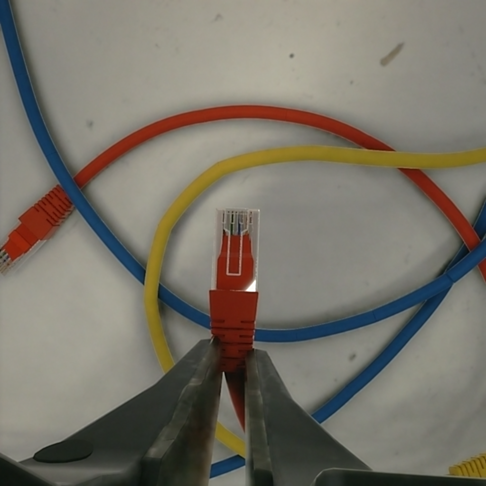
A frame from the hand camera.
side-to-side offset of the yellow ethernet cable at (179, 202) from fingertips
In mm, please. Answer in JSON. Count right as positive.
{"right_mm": -24}
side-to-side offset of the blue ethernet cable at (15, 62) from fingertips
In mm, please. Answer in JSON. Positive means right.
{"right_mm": -90}
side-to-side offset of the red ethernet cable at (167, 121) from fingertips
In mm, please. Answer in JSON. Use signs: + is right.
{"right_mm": -32}
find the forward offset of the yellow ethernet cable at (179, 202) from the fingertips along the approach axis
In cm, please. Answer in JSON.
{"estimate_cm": 6.7}
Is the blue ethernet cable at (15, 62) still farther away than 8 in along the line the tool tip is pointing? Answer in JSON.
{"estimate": false}
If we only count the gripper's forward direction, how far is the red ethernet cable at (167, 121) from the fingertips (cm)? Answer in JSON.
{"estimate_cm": 10.1}
